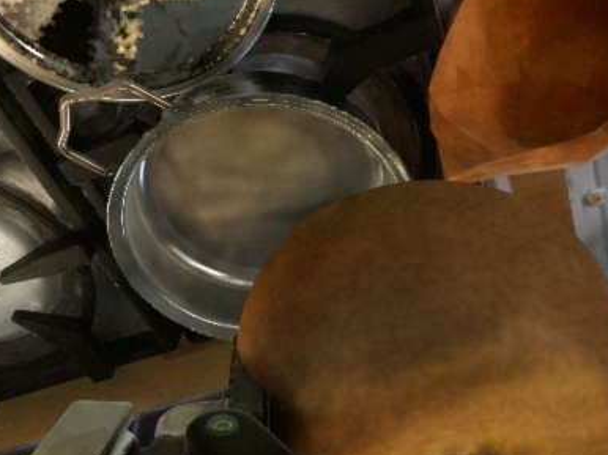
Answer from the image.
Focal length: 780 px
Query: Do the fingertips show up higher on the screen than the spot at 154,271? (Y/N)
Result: N
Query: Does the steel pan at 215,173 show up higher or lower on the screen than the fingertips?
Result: higher
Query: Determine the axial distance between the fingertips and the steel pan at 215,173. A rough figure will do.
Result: 0.11 m
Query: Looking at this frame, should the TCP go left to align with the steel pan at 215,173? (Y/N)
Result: Y
